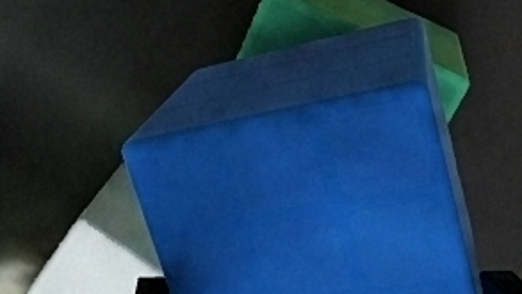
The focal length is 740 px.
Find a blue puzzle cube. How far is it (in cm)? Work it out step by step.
Pixel: (277, 227)
Opposite edges: (160, 261), (463, 191)
Apparent size = sqrt((463 - 160)^2 + (261 - 191)^2) = 311 px
Actual size: about 5.9 cm
Depth = focal length * actual size / apparent size = 740 * 5.9 / 311 = 14.0 cm
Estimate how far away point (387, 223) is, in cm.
13.1
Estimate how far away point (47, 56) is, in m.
0.279
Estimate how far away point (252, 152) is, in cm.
13.4
